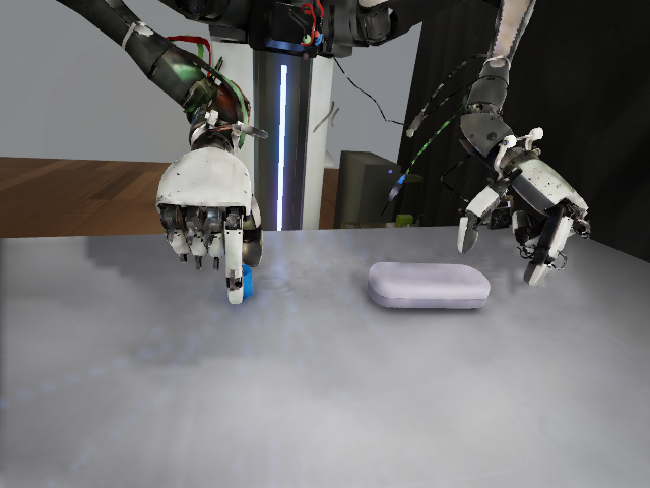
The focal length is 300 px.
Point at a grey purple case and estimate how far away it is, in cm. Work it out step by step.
Pixel: (423, 279)
Endpoints: (366, 285), (489, 285)
Span in the image = 489 − 366 = 123 px
True span ≈ 15.8 cm
Depth = focal length × true span / span in the image = 300 × 15.8 / 123 = 38.5 cm
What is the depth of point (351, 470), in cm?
21.7
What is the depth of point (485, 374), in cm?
30.8
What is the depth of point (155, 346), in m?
0.31
